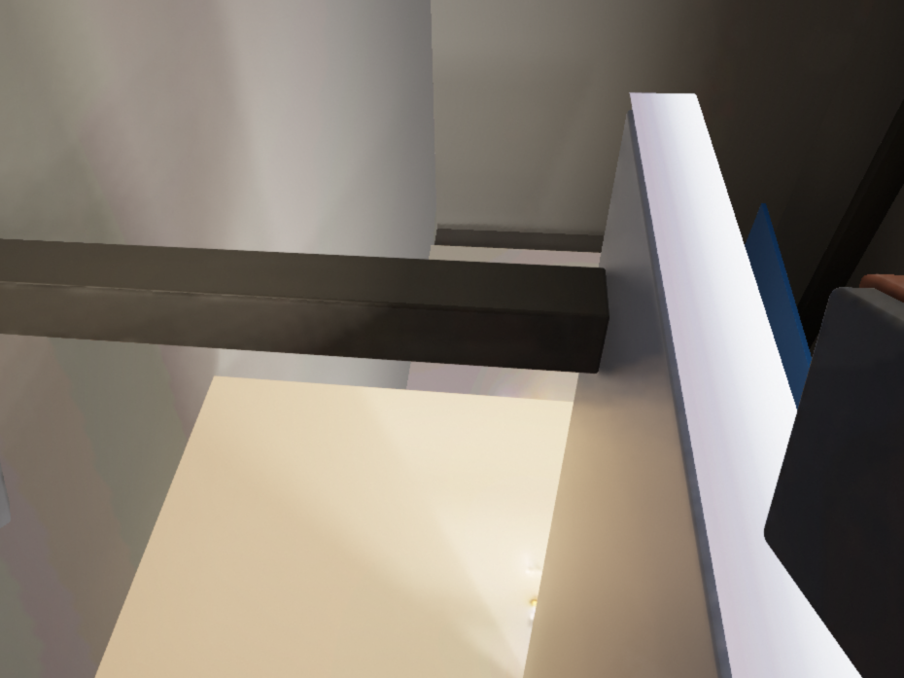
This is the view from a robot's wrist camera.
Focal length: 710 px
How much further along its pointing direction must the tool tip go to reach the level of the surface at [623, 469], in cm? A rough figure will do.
31 centimetres
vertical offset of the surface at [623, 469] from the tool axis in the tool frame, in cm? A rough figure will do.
down by 19 centimetres
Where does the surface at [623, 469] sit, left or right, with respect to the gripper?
right
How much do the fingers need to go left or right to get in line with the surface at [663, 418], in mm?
right by 114 millimetres
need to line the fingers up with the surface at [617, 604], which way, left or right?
right
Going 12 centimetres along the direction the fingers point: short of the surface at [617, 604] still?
yes
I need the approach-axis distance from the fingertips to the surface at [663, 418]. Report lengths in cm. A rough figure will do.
24 centimetres
